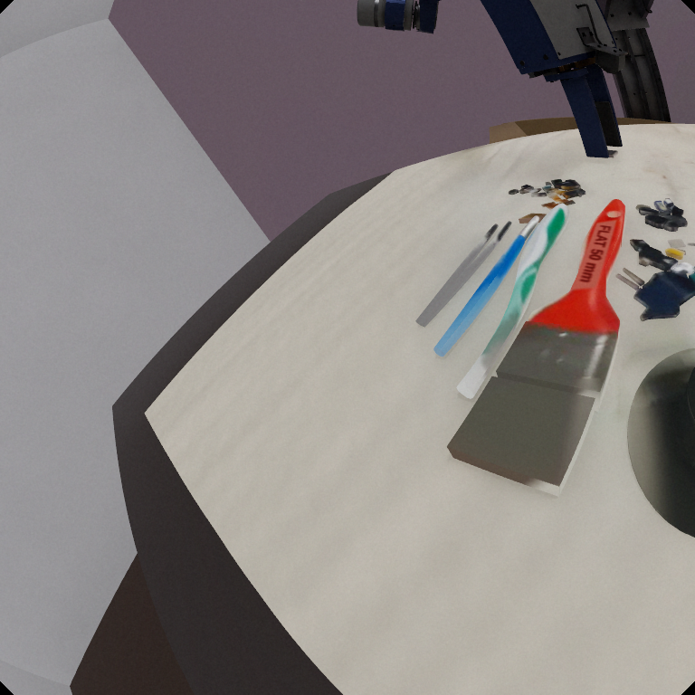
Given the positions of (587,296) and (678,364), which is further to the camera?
(587,296)

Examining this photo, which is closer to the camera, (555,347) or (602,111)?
(555,347)

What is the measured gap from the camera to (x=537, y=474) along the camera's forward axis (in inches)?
3.63

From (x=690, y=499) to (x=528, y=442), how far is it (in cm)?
6.7

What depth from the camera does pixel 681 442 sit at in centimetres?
6.9

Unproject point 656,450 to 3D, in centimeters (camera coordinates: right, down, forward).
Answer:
(10.8, 3.6, 7.6)

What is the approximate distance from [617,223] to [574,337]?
104 millimetres

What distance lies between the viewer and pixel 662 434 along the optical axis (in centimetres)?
7.8

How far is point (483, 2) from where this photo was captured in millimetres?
150

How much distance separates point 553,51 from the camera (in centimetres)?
14.7

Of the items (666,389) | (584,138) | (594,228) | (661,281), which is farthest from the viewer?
(584,138)

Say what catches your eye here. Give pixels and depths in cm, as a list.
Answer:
- blue brush [476,307]: 17.6 cm
- grey tweezers [440,298]: 20.3 cm
- red paint brush [507,439]: 10.8 cm

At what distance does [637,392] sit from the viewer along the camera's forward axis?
95 millimetres

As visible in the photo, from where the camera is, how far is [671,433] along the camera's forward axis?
0.075 meters

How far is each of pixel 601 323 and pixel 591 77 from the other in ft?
0.992

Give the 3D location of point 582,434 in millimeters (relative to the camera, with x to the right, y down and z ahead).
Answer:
(81, 30, 92)

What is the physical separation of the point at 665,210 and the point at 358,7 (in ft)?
1.646

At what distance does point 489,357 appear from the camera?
0.472 ft
